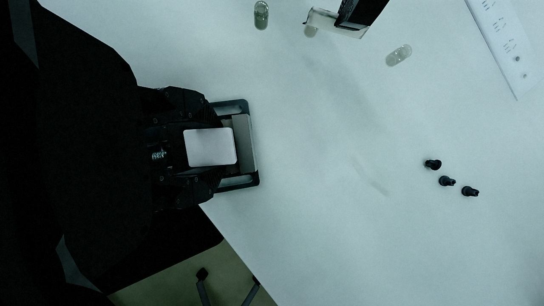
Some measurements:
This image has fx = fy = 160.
The white rectangular block is roughly 5.5 centimetres across.
In this photo, of the white rectangular block and the clear glass vial @ x=398, y=58, the more distant one is the clear glass vial.
